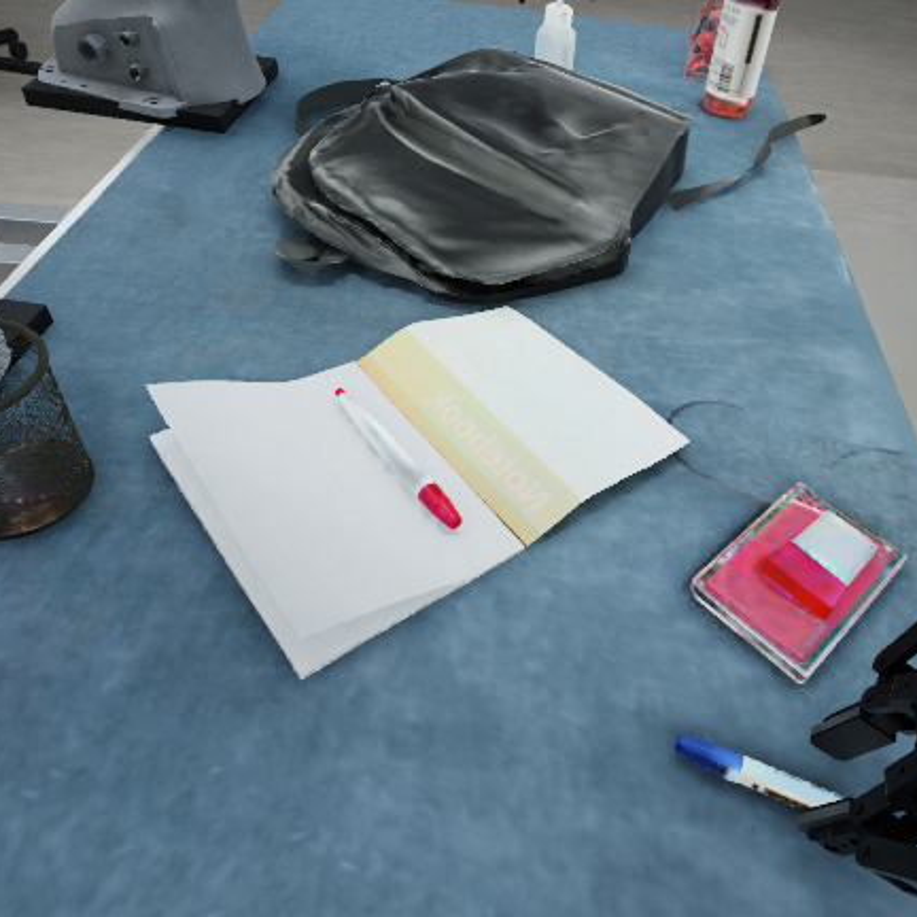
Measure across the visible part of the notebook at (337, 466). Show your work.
Real size ≈ 29.2 cm
Edge pixels: (212, 540), (555, 338)
Size in pixels = sqrt((555 - 212)^2 + (540 - 338)^2) = 398 px
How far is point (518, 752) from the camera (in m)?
0.388
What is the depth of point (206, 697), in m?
0.389
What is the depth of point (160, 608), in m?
0.420
